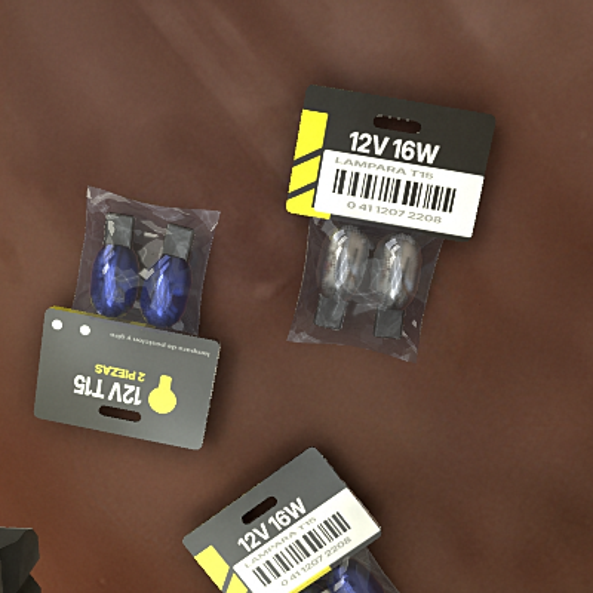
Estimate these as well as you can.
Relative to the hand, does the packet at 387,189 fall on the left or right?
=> right
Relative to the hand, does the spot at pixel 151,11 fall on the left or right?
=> left
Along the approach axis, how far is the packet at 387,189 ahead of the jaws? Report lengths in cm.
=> 11.2 centimeters
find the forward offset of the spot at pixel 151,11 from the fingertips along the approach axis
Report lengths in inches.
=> 4.8 inches
